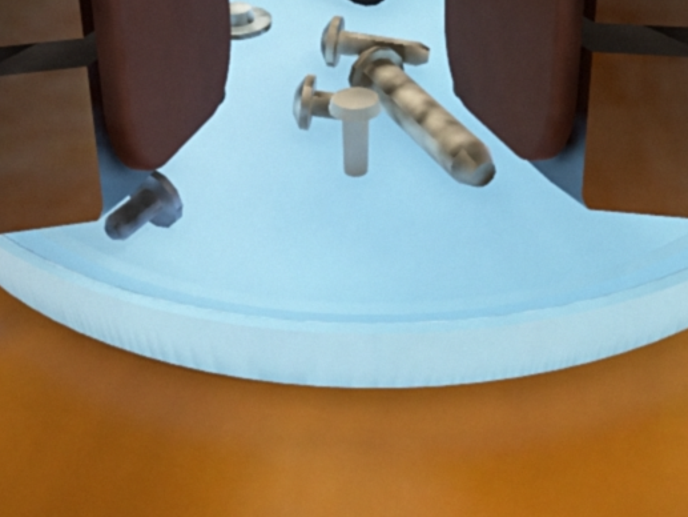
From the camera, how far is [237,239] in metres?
0.14

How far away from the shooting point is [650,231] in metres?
0.14

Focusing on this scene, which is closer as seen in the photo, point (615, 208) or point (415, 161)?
point (615, 208)

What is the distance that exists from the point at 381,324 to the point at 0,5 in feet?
0.15

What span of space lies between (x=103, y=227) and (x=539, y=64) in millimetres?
61

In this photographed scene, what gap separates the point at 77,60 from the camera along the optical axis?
10.9 centimetres

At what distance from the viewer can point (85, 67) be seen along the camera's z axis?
0.11m

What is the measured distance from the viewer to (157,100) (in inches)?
4.64

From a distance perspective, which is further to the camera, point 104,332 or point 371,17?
point 371,17

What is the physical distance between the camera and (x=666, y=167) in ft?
0.36

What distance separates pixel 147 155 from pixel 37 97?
0.043 feet

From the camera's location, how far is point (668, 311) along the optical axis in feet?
0.42

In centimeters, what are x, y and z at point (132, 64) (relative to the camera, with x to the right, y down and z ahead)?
(-2.0, -1.8, 11.1)

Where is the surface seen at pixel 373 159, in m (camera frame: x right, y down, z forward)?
(0.004, -0.013, 0.160)

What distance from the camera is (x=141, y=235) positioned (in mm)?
146

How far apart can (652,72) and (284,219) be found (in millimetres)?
55

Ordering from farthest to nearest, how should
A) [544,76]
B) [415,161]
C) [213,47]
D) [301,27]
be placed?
[301,27] > [415,161] > [213,47] > [544,76]
